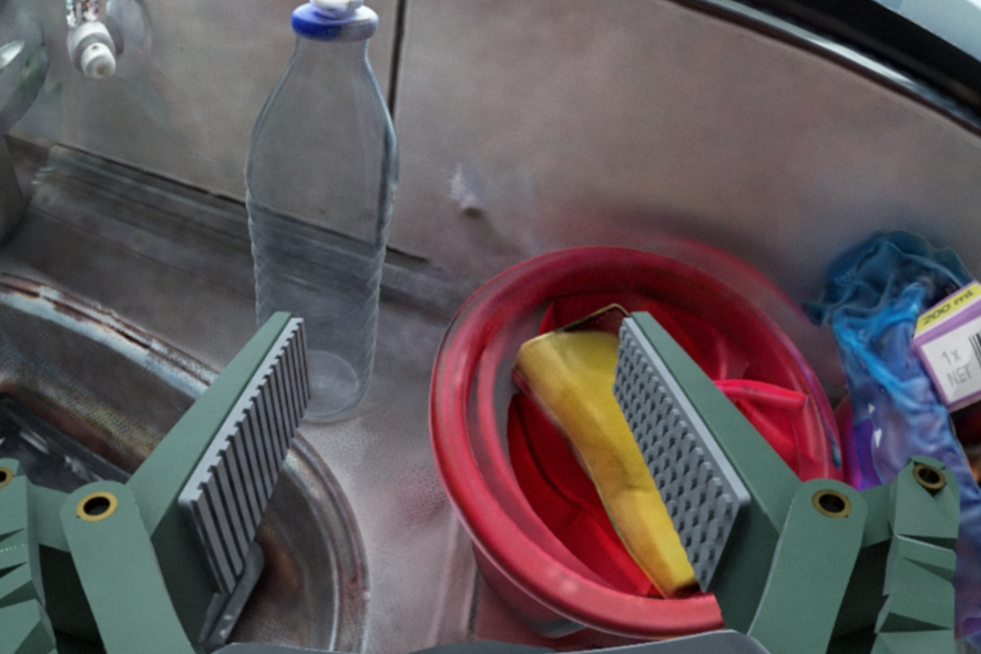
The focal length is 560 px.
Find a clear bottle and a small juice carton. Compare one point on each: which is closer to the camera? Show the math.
Clear bottle: pixel (326, 110), depth ≈ 18.3 cm
Small juice carton: pixel (968, 325), depth ≈ 14.5 cm
Comparison: 14.5 < 18.3
Closer: small juice carton
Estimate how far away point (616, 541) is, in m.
0.201
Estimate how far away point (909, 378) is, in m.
0.161
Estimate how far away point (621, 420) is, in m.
0.189
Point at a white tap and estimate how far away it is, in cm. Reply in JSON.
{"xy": [121, 14], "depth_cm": 28.9}
